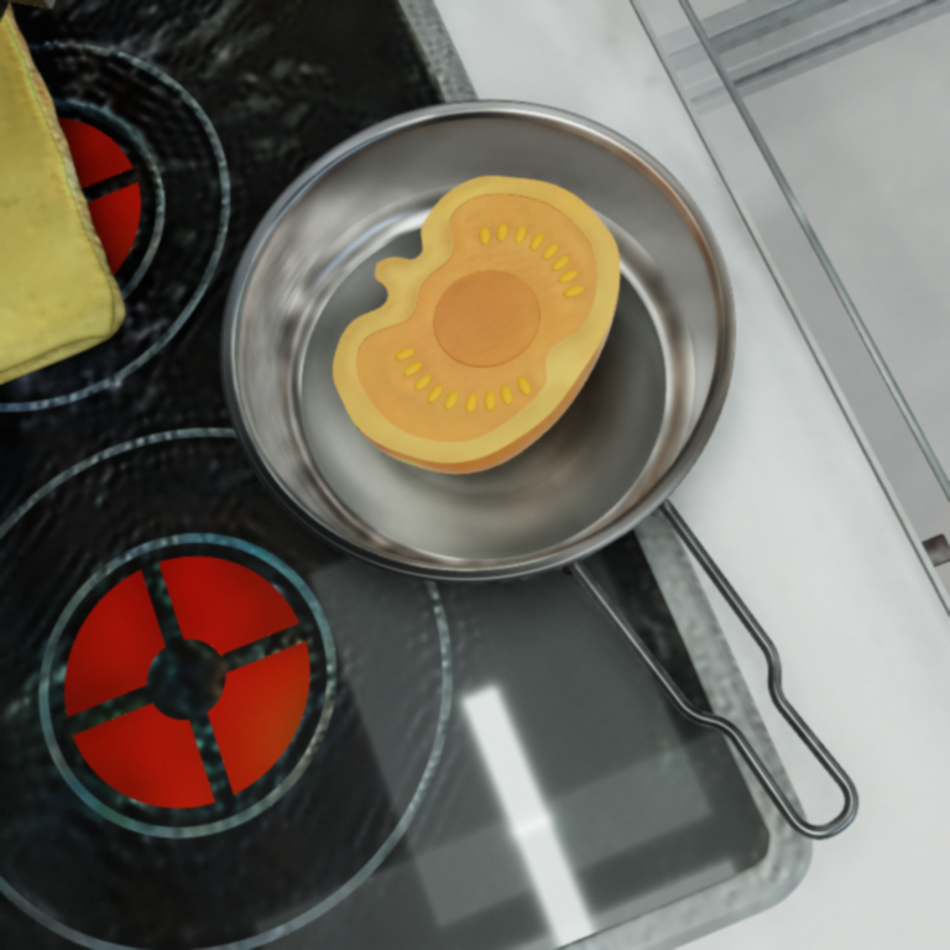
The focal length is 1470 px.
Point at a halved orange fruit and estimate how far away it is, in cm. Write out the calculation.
Location: (536, 337)
Edges: (375, 272), (588, 377)
Span in the image = sqrt((588 - 375)^2 + (377 - 272)^2) = 237 px
Actual span ≈ 4.7 cm
Distance = focal length * actual span / span in the image = 1470 * 4.7 / 237 = 29.2 cm
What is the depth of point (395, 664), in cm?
29.4
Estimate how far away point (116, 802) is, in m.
0.292
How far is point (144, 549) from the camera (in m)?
0.307
